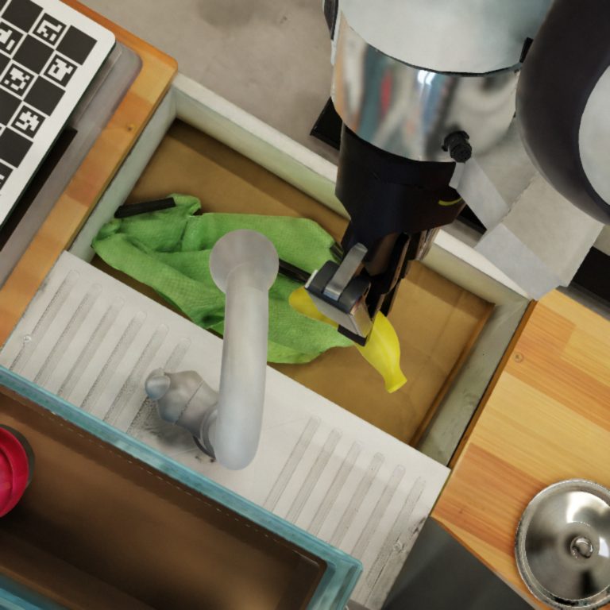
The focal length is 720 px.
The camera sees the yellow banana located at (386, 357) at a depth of 483 millimetres.
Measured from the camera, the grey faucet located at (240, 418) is 305 millimetres away.
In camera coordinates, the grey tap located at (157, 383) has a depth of 405 millimetres.
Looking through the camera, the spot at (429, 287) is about 630 millimetres away.
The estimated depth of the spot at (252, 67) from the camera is 1126 millimetres.
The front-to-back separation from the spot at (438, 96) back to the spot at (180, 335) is 221 millimetres.
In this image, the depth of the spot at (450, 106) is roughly 297 millimetres.
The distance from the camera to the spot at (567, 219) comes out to 310 millimetres.
